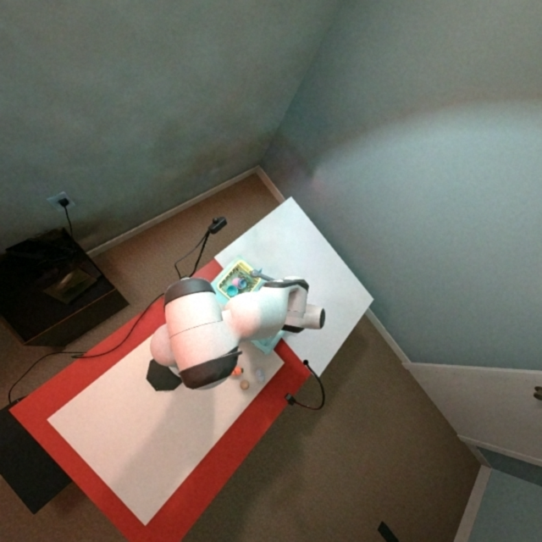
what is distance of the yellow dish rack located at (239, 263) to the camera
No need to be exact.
Roughly 118cm from the viewpoint.
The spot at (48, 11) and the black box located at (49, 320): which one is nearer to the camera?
The spot at (48, 11), I think.
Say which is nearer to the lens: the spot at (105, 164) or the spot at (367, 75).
The spot at (105, 164) is the nearer one.
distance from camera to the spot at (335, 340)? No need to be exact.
The camera is 138cm from the spot at (335, 340).
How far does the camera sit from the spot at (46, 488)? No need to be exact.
107cm from the camera.
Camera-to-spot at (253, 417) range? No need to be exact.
I'd estimate 113cm.
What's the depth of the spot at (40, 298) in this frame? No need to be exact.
It's 120cm away.
